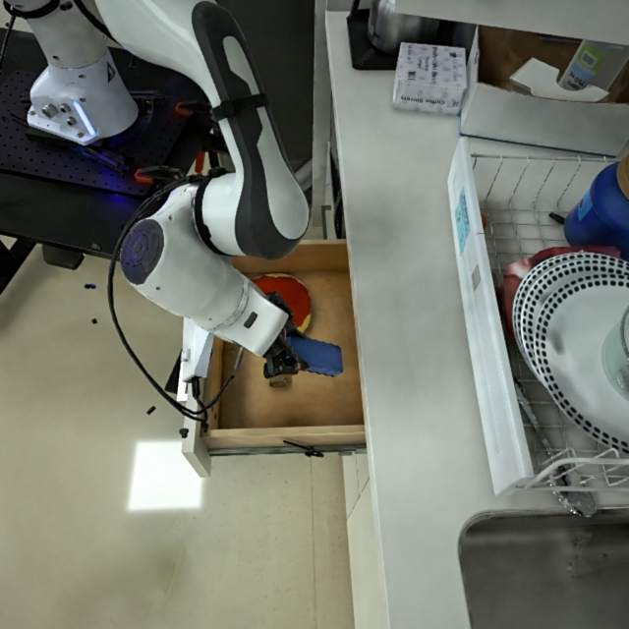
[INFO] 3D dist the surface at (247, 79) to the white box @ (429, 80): 0.655 m.
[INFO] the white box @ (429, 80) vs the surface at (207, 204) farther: The white box @ (429, 80).
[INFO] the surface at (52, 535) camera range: 1.398 m.
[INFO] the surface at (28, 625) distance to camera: 1.285 m.
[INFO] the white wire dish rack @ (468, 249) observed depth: 0.735 m.
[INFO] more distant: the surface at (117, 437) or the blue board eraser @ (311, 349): The surface at (117, 437).
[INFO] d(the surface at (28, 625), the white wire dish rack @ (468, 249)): 1.458 m.
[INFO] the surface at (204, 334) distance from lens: 0.669 m.
